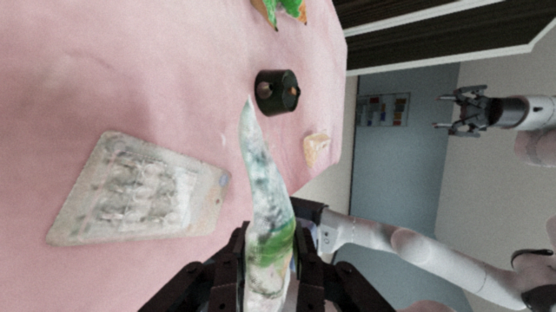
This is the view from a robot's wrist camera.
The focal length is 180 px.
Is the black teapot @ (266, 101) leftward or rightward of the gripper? left
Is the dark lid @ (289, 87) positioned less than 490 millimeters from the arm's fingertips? yes
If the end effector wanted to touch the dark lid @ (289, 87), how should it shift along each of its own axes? right 2.9 centimeters, up 14.6 centimeters and forward 25.2 centimeters
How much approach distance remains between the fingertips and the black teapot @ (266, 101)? roughly 22.9 centimeters
